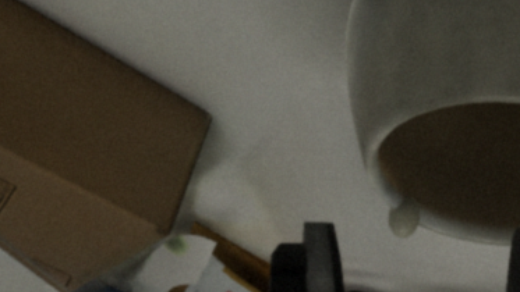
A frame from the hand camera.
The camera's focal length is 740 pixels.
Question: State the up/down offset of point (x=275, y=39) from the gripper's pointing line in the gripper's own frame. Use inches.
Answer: 0.8 inches up

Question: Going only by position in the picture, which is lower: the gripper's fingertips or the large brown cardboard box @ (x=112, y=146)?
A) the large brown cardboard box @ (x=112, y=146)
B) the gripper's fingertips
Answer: B

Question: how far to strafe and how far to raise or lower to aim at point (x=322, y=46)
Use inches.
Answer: 0.5 inches left, 0.7 inches up

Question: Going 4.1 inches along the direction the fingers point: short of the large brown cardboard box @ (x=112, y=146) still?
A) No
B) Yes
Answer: B

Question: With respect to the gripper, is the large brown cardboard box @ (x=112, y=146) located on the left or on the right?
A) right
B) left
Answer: B

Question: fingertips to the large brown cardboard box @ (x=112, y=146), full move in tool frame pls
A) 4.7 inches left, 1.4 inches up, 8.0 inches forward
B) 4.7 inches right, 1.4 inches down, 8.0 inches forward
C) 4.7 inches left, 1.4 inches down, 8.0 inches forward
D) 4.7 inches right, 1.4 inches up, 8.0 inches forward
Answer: C

